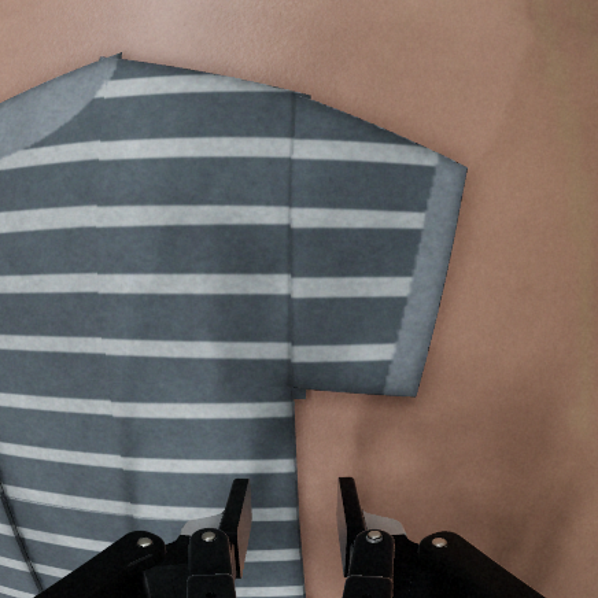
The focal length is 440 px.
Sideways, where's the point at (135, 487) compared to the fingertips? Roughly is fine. Estimate: 7 centimetres left.
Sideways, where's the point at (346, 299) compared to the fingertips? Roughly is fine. Estimate: 2 centimetres right.
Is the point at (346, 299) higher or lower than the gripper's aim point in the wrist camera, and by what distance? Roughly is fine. Estimate: 8 centimetres up.
